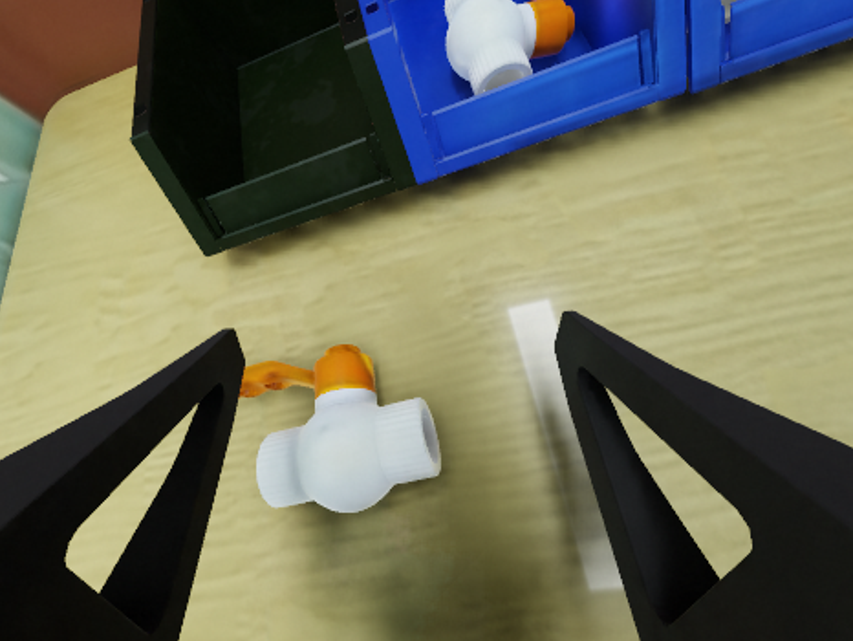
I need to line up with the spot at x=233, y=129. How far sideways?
10.8 cm left
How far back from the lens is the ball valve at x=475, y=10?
Around 20.2 cm
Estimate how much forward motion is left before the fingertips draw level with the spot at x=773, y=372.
Around 2.2 cm
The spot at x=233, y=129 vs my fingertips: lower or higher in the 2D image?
Higher
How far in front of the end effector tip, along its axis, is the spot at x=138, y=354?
Around 8.7 cm
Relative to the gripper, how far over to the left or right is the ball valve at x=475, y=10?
3.9 cm right
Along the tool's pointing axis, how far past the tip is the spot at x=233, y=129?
Around 19.2 cm
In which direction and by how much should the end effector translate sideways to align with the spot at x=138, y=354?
15.4 cm left
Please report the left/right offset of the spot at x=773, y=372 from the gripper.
14.4 cm right
